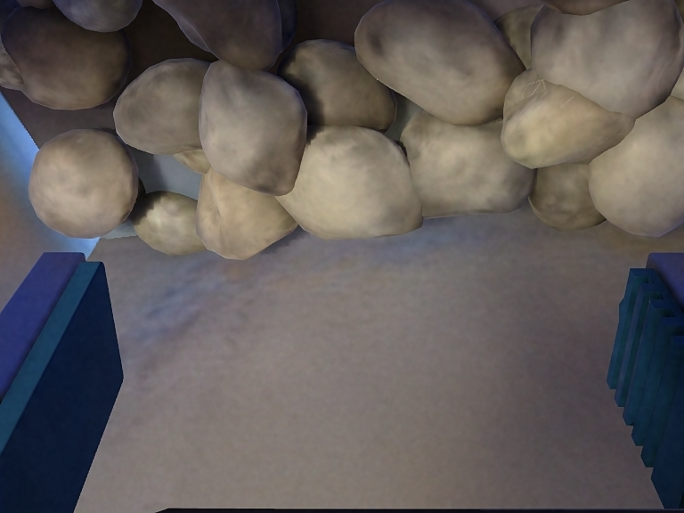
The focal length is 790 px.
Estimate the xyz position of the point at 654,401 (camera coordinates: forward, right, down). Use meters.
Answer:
(0.104, 0.041, 0.019)

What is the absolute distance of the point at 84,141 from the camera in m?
0.37

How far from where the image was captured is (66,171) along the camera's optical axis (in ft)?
1.19

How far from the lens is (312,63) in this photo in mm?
303

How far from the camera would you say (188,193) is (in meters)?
0.41

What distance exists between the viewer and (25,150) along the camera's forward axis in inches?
16.15

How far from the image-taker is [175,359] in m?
0.35

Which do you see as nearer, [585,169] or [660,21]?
[660,21]

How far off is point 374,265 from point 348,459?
103 mm

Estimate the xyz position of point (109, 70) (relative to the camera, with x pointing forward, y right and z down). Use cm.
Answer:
(34.6, -10.2, -8.1)

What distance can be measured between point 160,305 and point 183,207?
0.05 m

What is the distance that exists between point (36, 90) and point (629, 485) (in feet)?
0.95

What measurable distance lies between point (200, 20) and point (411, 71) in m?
0.08

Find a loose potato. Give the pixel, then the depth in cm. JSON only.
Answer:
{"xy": [549, 135], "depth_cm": 27.0}

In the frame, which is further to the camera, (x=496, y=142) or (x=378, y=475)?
(x=496, y=142)

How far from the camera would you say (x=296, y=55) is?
1.006 feet

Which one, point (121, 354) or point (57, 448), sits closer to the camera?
point (57, 448)

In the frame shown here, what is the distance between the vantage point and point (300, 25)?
330 mm
